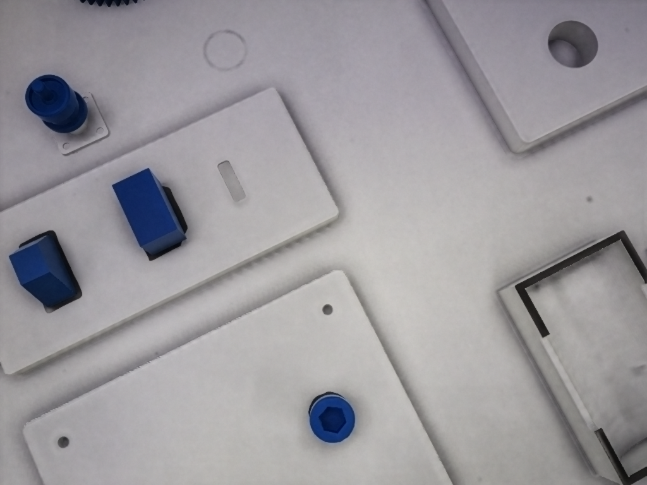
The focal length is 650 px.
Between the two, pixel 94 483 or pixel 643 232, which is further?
pixel 643 232

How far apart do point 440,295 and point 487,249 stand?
0.90 inches

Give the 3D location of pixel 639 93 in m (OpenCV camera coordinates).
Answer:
(0.110, -0.052, 0.226)

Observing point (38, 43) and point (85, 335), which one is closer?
point (85, 335)

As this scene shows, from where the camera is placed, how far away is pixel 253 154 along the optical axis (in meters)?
0.21

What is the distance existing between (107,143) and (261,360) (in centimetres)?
9.2

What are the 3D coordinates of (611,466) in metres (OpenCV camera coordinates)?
(0.085, 0.066, 0.191)

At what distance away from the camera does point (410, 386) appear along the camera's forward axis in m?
0.21

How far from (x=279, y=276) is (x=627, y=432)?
0.407ft

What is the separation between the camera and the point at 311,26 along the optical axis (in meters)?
0.23

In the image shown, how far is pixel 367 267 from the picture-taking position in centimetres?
21.8

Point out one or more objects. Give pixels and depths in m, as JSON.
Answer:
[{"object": "blue upright block", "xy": [36, 261], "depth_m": 0.191}, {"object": "blue stepped cylinder", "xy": [59, 99], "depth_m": 0.200}, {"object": "small blue cylinder", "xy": [336, 415], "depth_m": 0.188}]

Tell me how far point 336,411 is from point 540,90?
12.4 centimetres

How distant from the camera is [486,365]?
21.4 cm

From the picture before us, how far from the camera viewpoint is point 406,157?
225 mm

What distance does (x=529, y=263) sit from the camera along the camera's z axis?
0.22 metres

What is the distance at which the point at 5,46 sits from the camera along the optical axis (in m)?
0.23
